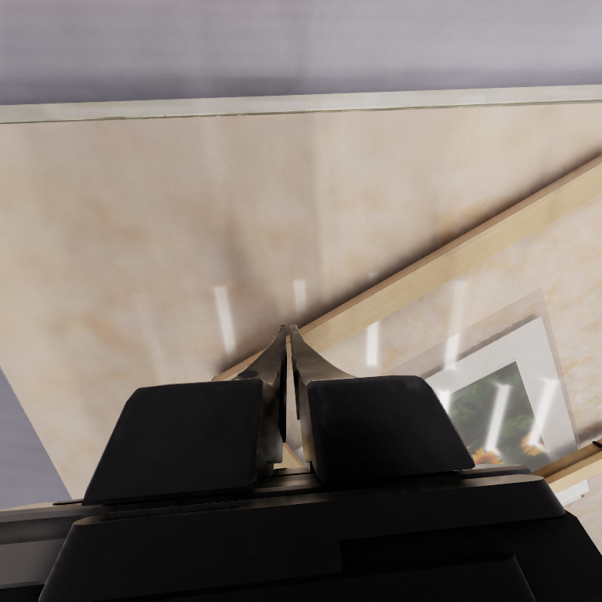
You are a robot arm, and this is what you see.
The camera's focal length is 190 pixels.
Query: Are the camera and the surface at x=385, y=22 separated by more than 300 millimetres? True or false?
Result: False.
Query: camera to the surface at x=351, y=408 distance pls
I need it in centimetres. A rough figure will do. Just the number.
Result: 3
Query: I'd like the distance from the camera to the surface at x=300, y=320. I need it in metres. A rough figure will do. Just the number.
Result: 0.18
